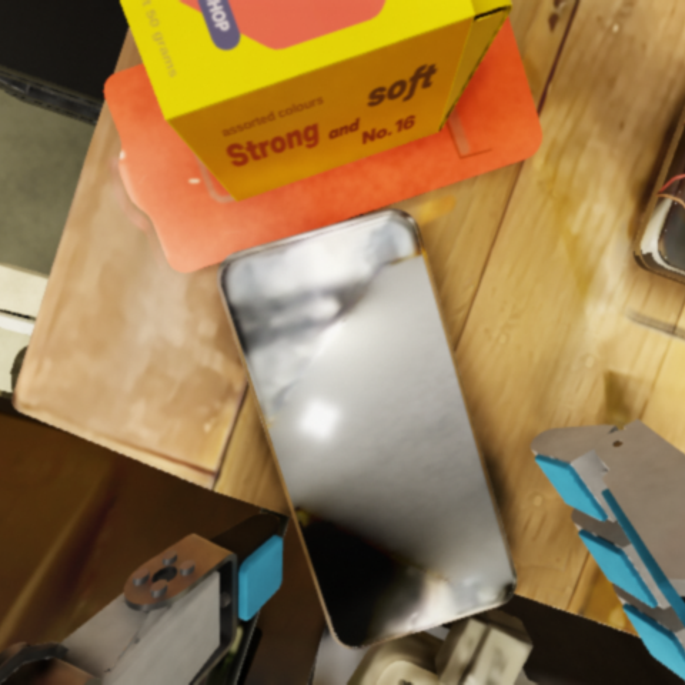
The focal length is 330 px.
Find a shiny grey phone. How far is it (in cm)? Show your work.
Pixel: (371, 366)
Opposite edges: (310, 229), (425, 629)
Size in the image = √((425 - 310)² + (629 - 229)²) = 416 px
Real size ≈ 16.1 cm
Distance = focal length · real size / size in the image = 330 · 16.1 / 416 = 12.8 cm
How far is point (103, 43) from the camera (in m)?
0.48
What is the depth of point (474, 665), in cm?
15.1
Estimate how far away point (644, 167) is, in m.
0.14
